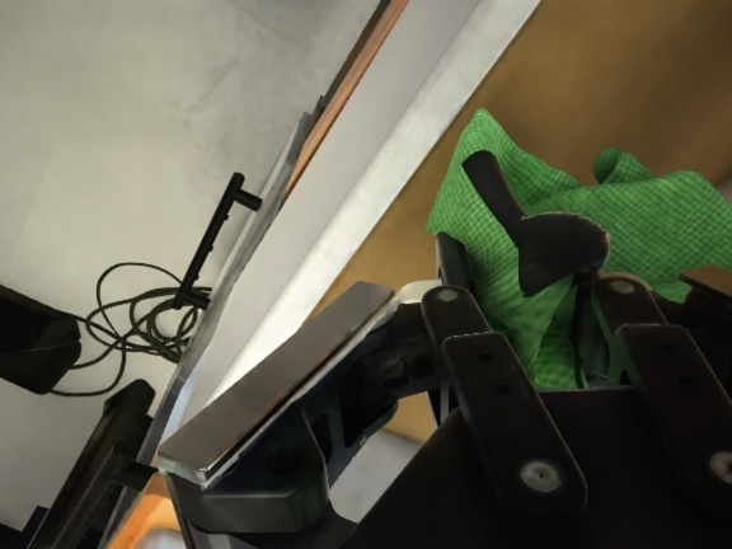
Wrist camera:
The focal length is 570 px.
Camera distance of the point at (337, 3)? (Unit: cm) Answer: 65.6
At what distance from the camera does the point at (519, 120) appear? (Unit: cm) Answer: 23.1
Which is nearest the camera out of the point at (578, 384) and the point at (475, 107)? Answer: point at (578, 384)
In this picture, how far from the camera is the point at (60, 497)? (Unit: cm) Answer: 87.7
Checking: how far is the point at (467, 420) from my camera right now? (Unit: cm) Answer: 9.0
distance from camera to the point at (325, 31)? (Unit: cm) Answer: 67.4
